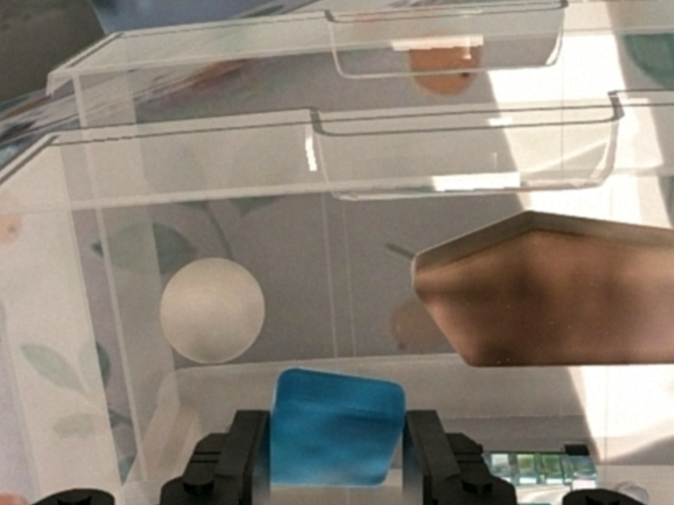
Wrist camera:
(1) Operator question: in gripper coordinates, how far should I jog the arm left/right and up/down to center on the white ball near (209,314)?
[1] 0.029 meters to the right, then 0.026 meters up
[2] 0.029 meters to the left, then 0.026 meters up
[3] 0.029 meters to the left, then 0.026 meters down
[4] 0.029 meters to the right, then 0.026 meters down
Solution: 2
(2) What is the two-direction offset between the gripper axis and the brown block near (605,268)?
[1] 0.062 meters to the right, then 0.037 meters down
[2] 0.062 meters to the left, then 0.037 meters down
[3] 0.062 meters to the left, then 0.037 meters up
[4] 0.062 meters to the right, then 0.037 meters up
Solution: 4
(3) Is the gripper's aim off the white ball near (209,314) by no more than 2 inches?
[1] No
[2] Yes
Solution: 2
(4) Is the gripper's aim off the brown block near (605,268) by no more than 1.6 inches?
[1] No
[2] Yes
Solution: 1
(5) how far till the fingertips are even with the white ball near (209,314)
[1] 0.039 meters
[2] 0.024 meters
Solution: 2
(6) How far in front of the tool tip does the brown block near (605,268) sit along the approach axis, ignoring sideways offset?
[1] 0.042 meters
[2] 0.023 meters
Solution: 2
